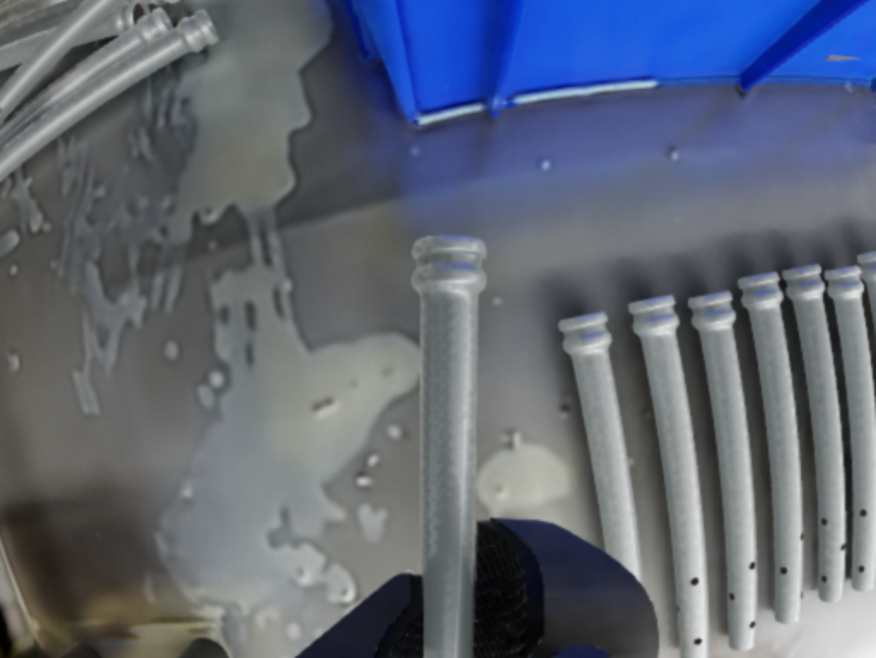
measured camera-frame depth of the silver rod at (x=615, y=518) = 154 mm
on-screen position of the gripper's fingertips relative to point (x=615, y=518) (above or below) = below
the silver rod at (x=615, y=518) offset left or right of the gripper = right 52 mm
